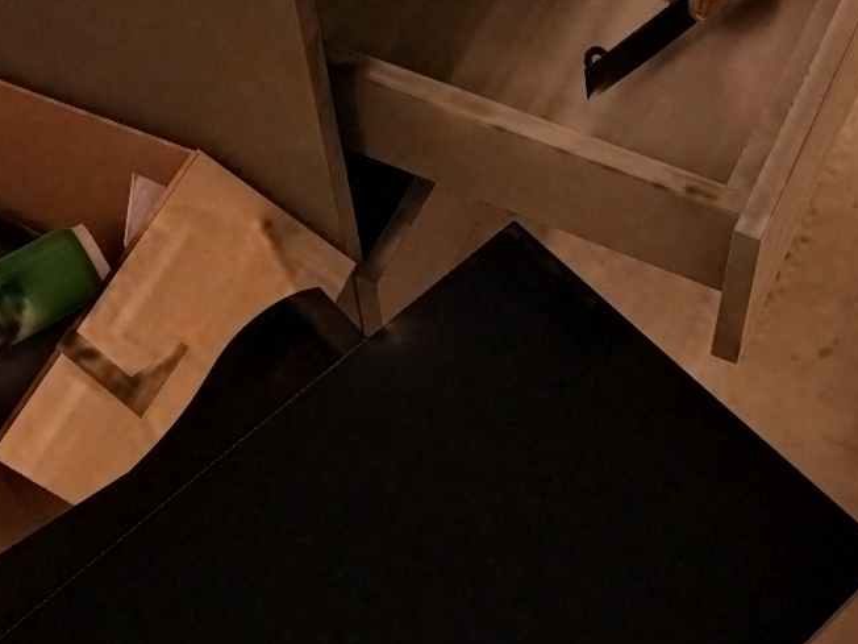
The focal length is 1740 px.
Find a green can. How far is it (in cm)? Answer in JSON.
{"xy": [21, 282], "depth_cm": 137.6}
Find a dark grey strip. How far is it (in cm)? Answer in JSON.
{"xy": [658, 30], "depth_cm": 127.1}
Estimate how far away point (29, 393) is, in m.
1.199
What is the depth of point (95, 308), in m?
1.236
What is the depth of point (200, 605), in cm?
80.1
